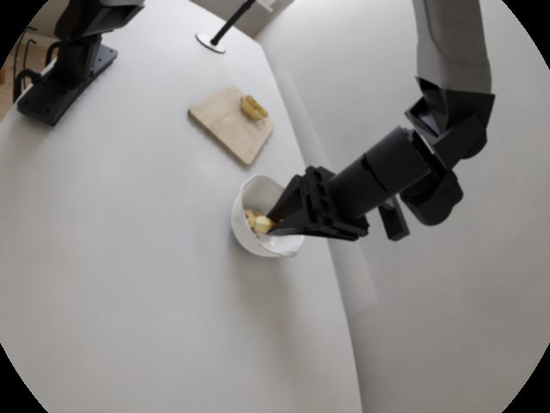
Q: I need the actual distance from the apple slice near (x=245, y=105) to the wooden cutting board near (x=241, y=132), not the on-screen one. Measure in m. Format: JSON
A: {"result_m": 0.087}
Q: Please report the distance between the lens and the apple slice near (x=245, y=105). Measure in m. Format: JSON
A: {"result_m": 0.432}
Q: Is the spot at pixel (x=292, y=168) more remote from the camera than the wooden cutting board near (x=241, y=132)? Format: JSON
A: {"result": true}
Q: the spot at pixel (x=345, y=408) further from lens than the spot at pixel (x=90, y=285)
Format: JSON
A: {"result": true}
Q: What's the length of the vector from the spot at pixel (x=414, y=250) to the spot at pixel (x=204, y=155) (m)? Format: JSON
A: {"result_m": 0.413}
